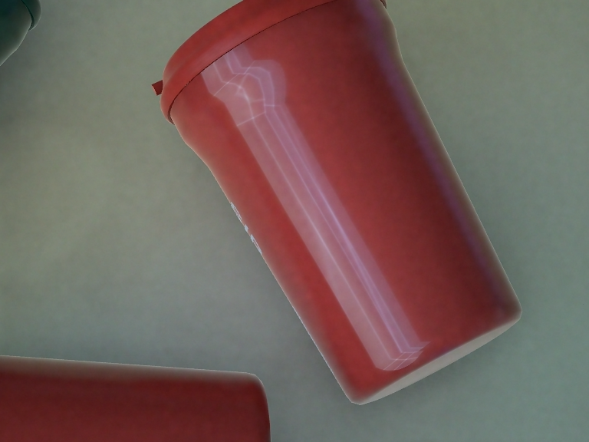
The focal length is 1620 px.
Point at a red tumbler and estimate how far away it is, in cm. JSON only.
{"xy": [363, 158], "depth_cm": 53.1}
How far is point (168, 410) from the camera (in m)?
0.510
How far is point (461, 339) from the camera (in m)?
0.524
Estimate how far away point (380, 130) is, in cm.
53.5
